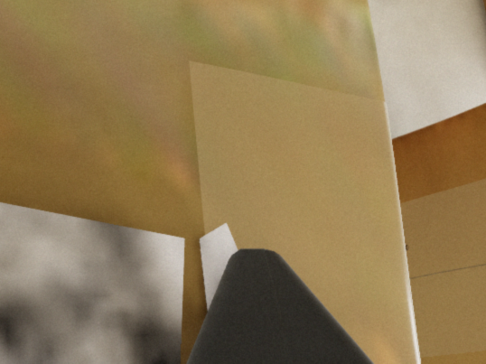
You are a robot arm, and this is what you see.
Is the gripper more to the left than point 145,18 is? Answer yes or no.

No.

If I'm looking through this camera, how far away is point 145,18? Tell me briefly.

The z-distance from the camera to point 145,18 is 92 millimeters.

